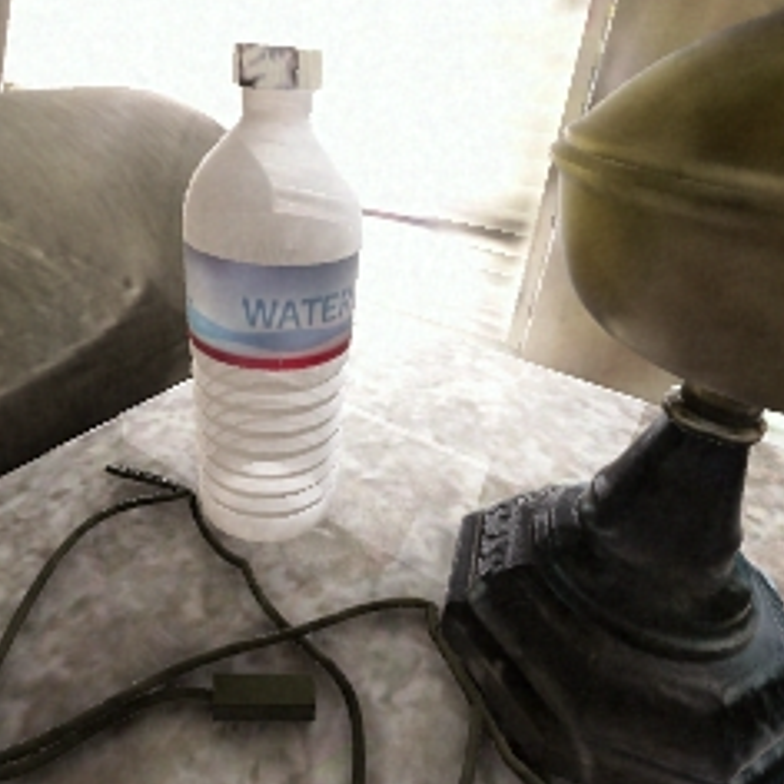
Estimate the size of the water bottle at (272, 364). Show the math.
Physical size ≈ 17.3 cm
Opposite edges: (272, 89), (272, 540)
Apparent size = 540 - 89 = 451 px
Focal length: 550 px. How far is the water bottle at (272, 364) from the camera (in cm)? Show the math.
Depth = focal length · physical size / apparent size = 550 · 17.3 / 451 = 21.1 cm
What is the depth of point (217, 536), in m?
0.247
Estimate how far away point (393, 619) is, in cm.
21.8
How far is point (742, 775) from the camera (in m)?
0.163
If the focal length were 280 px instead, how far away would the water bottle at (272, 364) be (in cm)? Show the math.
Depth = focal length · physical size / apparent size = 280 · 17.3 / 451 = 10.7 cm
